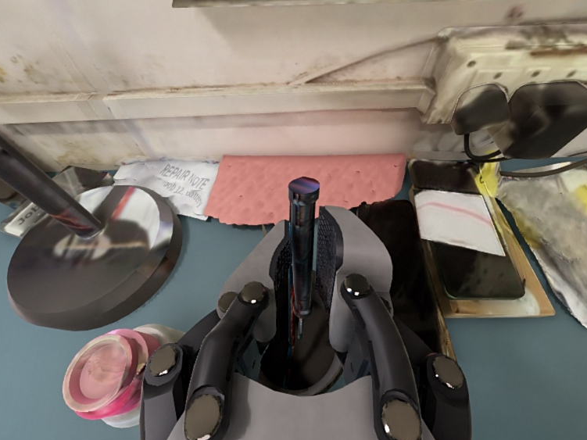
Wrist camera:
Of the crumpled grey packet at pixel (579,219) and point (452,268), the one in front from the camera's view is point (452,268).
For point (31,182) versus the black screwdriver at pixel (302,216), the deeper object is point (31,182).
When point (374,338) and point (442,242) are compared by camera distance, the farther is point (442,242).
